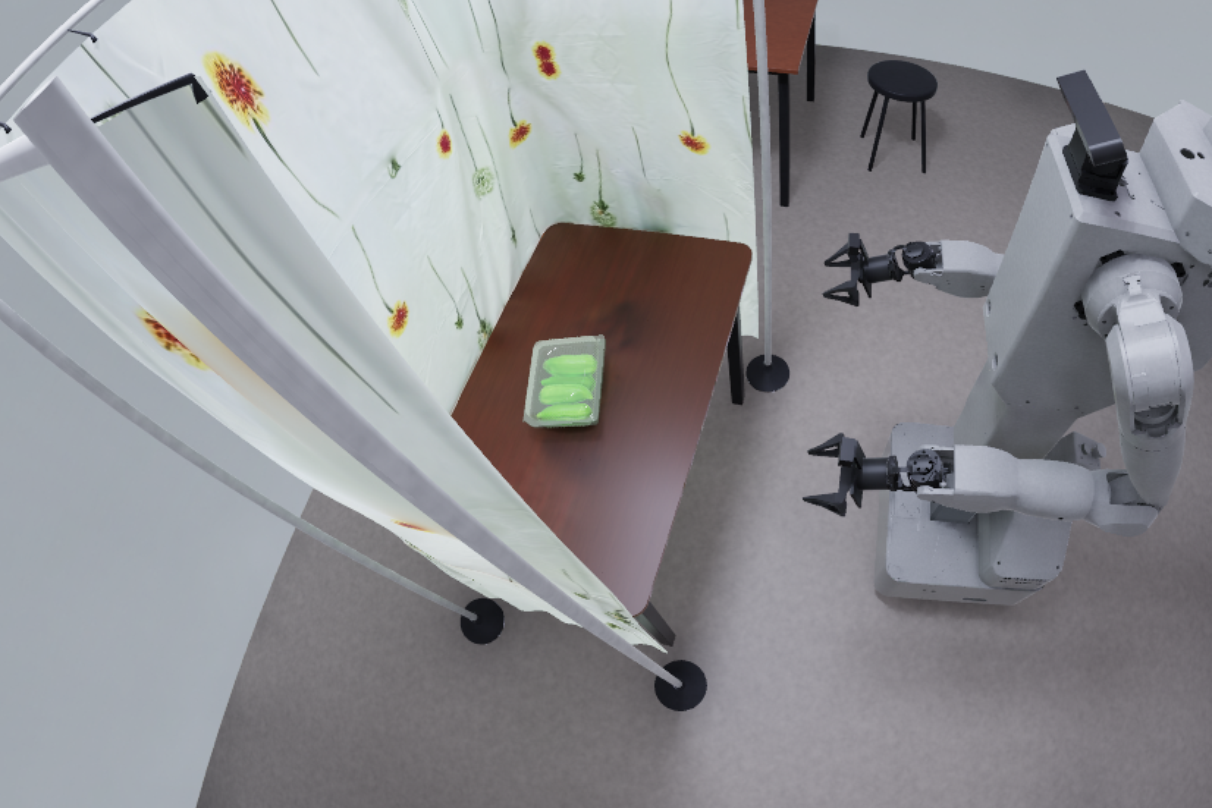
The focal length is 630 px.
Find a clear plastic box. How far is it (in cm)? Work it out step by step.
Location: (571, 361)
Edges: (528, 377), (601, 384)
Size in pixels = √((601 − 528)² + (384 − 377)²) = 73 px
Physical size ≈ 16.5 cm
Distance = focal length × physical size / size in pixels = 630 × 16.5 / 73 = 142.4 cm
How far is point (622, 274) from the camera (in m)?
1.62
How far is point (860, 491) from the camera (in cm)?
107.6
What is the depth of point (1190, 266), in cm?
63.9
